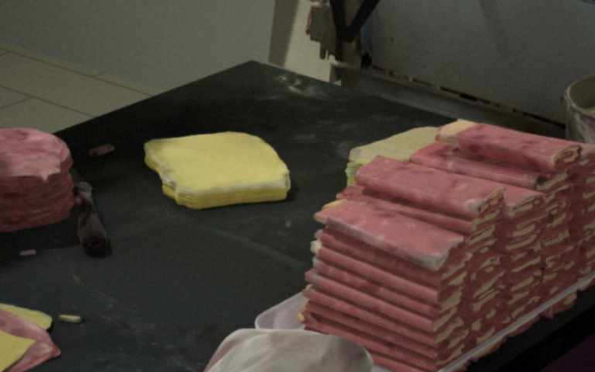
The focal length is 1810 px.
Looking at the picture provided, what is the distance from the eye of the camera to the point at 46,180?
1.742 metres

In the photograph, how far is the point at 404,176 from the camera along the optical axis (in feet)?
5.078

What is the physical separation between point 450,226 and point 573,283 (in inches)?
8.56

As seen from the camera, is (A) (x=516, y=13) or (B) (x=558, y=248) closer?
(B) (x=558, y=248)

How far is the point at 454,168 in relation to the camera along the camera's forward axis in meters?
1.648

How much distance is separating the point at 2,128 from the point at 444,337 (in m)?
0.559

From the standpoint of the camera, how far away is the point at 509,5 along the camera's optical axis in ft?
7.081

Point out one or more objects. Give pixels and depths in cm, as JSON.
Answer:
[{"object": "pink folded meat", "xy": [536, 151], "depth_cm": 161.1}, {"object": "pink ham slices", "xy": [31, 149], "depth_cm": 178.5}, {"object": "knife", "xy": [97, 243], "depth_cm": 172.9}]

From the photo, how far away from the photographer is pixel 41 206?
1781mm

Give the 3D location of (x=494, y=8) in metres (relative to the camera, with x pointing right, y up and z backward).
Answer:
(0.236, 0.212, -2.173)

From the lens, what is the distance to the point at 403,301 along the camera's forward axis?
1.495 meters

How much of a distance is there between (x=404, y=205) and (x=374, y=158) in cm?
6.3

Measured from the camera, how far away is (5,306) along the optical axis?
1.620 m

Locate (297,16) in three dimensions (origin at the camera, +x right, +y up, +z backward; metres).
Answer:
(0.000, 0.220, -2.355)

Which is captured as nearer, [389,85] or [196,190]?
[196,190]

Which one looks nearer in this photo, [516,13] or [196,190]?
[196,190]

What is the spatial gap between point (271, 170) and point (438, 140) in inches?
11.08

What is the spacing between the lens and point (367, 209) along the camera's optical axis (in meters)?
1.535
